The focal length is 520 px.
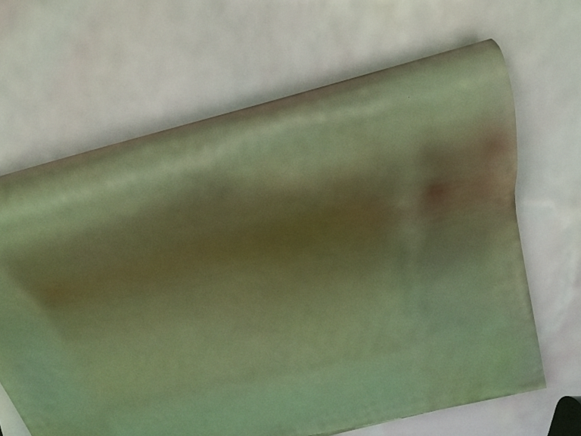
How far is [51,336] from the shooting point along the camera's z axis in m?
0.292

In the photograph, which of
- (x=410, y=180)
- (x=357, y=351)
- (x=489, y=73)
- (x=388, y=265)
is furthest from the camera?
(x=357, y=351)

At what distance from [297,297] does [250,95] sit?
112 mm

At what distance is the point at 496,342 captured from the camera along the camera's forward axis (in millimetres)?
305

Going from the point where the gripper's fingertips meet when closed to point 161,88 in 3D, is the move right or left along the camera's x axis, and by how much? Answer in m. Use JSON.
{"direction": "left", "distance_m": 0.059}

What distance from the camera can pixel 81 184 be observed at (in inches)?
9.38

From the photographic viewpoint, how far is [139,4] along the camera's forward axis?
0.754 feet

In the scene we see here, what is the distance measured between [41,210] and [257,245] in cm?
10.5

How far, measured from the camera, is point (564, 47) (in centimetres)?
24.4

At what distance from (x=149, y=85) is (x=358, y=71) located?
0.099 metres

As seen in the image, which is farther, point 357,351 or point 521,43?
point 357,351

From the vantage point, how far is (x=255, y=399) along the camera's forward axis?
0.317m

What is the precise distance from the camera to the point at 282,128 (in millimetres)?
231

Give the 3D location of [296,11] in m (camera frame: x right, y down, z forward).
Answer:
(0.002, -0.092, 0.234)

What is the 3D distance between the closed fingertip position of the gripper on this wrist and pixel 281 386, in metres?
0.237

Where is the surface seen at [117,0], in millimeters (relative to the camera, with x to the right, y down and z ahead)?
(-77, -97, 229)

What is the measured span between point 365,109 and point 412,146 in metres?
0.028

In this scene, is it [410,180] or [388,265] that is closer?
[410,180]

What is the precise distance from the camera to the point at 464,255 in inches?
11.05

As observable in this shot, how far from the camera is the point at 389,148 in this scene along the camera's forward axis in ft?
0.773

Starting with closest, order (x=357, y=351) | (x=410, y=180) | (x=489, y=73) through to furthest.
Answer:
1. (x=489, y=73)
2. (x=410, y=180)
3. (x=357, y=351)

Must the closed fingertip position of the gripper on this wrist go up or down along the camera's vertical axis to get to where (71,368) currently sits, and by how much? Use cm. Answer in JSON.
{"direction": "down", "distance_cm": 5.7}

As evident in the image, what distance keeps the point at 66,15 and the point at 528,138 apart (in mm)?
226

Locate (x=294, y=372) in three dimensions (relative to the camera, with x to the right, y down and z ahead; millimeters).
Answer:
(2, 91, 309)

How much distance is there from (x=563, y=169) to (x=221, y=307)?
0.192m

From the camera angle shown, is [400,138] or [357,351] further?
[357,351]

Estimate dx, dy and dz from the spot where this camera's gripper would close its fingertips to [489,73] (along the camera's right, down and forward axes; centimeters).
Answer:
(8.6, -9.3, 13.7)
